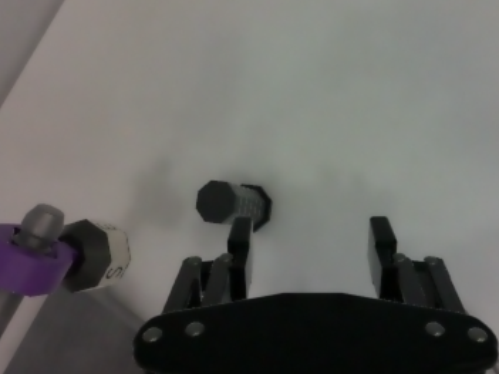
How far ahead, along the approach direction, is pixel [0, 130] from the gripper fingers?
[A] 197 millimetres
[B] 112 millimetres
[C] 63 millimetres
[D] 36 millimetres
A
Sideways, where's pixel [0, 130] compared to the fingertips?
[A] right 237 millimetres
[B] left 237 millimetres
B
